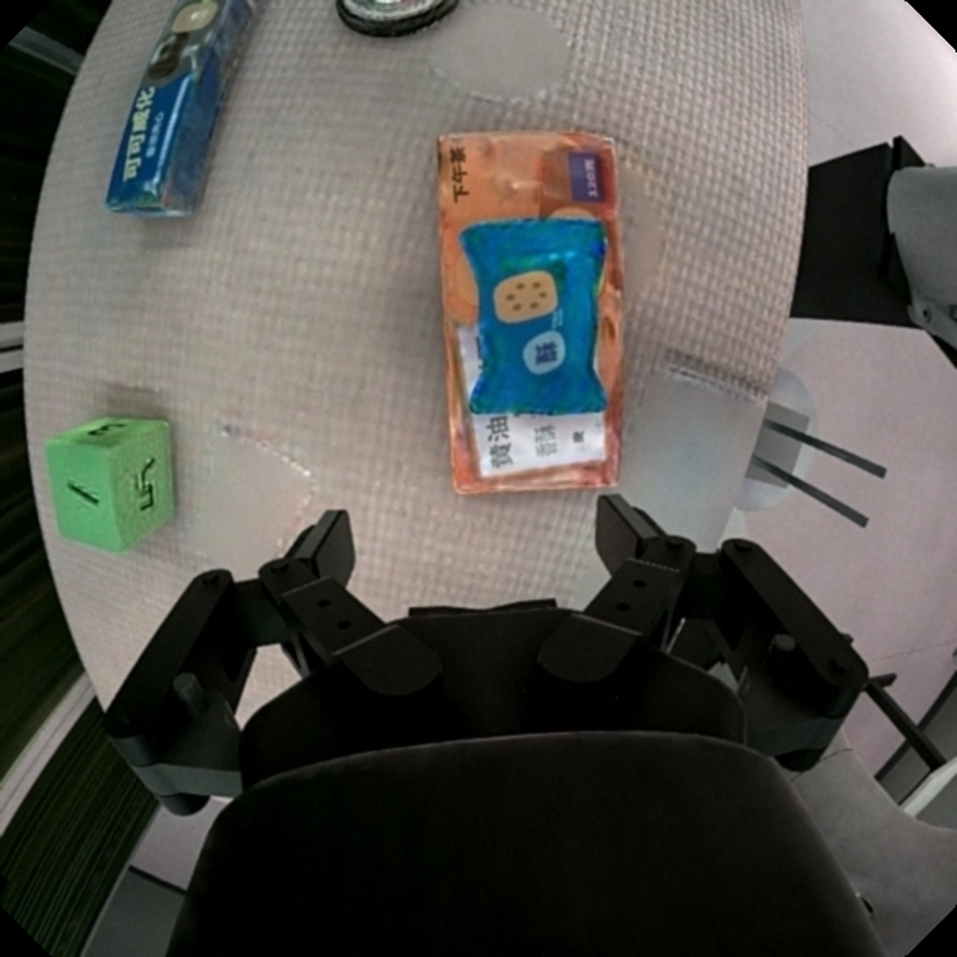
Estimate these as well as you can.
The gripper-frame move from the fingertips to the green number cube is 23.5 centimetres to the left, 0.1 centimetres up and 5.7 centimetres forward.
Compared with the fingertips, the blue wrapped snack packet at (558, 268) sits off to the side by 4.3 centimetres to the right.
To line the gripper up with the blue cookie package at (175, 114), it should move 17.9 centimetres to the left and 22.4 centimetres up.
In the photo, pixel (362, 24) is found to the left of the gripper.
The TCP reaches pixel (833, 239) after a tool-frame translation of 35.4 centimetres to the right, 19.2 centimetres up and 18.6 centimetres forward.
